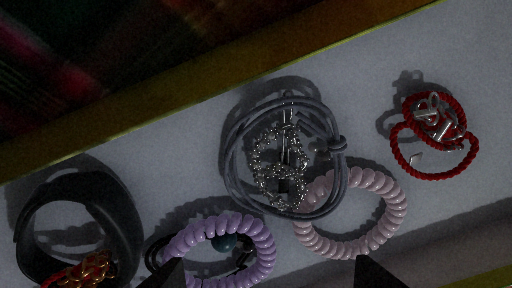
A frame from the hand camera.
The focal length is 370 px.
According to the camera on the gripper, do we move up or down to point at the gray elastic hair tie at (334,148)? Answer: Up.
From the wrist cam's point of view, where is the beaded hair clip relative to the gripper's aim, horizontally and vertically? Answer: Right by 0.2 inches, up by 0.5 inches.
How far is the red cord accessory at (430,118) from the tool's pointing line, up or down, in the wrist camera image? Answer: Up by 1.3 inches.
Gripper pointing at the lavender spiral hair tie at (259,239) with under 0.54 inches of offset from its axis? (yes/no) Answer: No.
